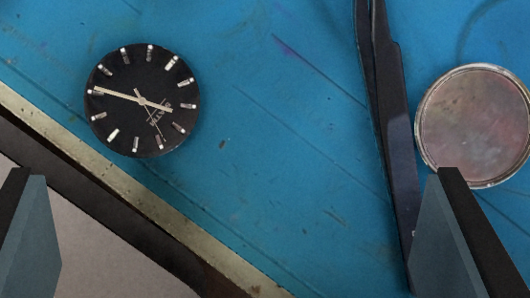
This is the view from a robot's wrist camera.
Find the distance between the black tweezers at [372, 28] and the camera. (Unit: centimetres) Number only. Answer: 18.8
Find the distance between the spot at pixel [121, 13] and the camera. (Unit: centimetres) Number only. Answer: 19.2
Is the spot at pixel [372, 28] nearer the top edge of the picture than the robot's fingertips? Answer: yes
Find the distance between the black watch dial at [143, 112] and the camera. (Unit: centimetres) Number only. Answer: 19.0
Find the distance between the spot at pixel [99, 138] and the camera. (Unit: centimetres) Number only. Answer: 19.0
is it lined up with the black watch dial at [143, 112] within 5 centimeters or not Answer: yes
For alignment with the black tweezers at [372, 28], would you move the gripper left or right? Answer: right
